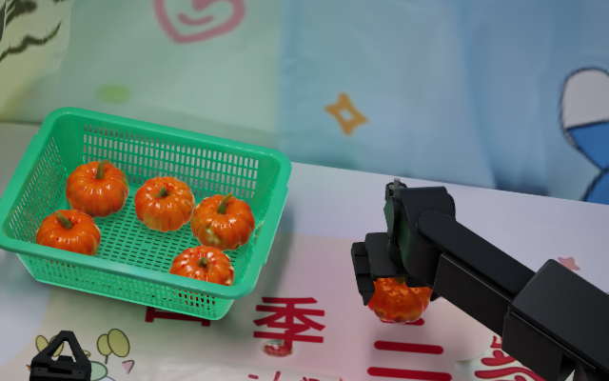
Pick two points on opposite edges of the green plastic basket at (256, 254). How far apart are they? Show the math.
Actual span ≈ 35.8 cm
Edge pixels: (9, 182), (272, 241)
Apparent span = sqrt((272 - 9)^2 + (241 - 182)^2) = 270 px
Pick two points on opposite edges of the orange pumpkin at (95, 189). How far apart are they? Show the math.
Actual span ≈ 8.7 cm
Edge pixels: (65, 194), (128, 184)
Apparent span = sqrt((128 - 65)^2 + (194 - 184)^2) = 64 px
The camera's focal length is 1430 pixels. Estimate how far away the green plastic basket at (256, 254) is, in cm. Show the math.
Distance from the camera = focal length * actual span / apparent span = 1430 * 35.8 / 270 = 189.6 cm
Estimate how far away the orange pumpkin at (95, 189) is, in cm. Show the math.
Distance from the camera = focal length * actual span / apparent span = 1430 * 8.7 / 64 = 194.4 cm
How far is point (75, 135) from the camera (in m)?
2.001
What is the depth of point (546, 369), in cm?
155.3
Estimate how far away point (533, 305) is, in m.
1.522
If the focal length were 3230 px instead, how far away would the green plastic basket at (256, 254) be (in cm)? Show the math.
Distance from the camera = focal length * actual span / apparent span = 3230 * 35.8 / 270 = 428.3 cm
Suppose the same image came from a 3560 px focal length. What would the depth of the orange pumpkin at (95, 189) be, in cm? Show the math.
Distance from the camera = focal length * actual span / apparent span = 3560 * 8.7 / 64 = 483.9 cm
